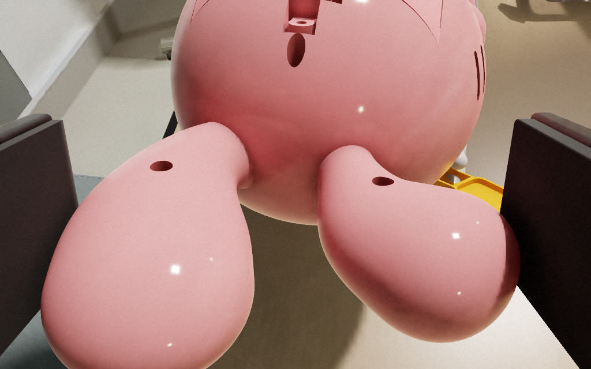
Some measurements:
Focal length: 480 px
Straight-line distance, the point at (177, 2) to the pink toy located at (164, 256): 171.5 cm.
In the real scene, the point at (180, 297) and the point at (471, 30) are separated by 9.4 cm, point to point.
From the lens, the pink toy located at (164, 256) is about 7.1 cm away.
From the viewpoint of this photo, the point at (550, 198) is 7.5 cm away.
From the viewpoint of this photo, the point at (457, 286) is 7.3 cm away.
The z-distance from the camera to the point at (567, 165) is 7.0 cm.
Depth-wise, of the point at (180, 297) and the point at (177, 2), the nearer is the point at (180, 297).
